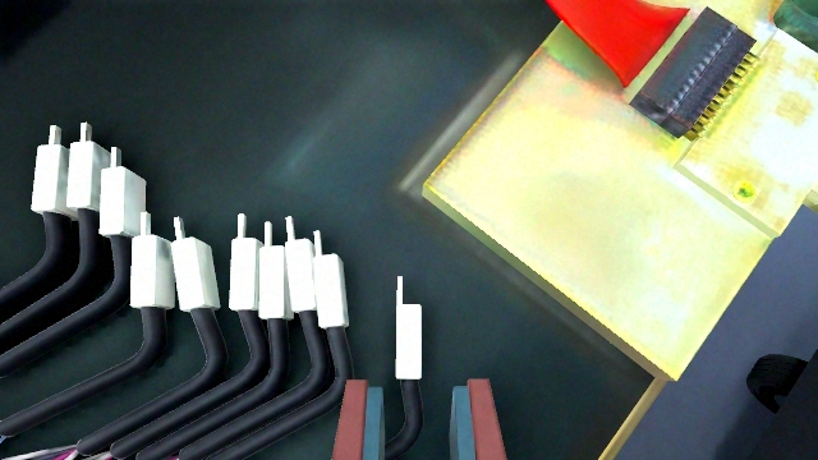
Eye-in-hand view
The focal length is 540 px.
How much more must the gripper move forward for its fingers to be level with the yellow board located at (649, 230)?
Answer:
0.043 m
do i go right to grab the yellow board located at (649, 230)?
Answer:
yes
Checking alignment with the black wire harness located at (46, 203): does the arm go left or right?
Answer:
left
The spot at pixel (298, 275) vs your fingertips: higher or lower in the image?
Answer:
higher
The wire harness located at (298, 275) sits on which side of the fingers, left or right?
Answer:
left
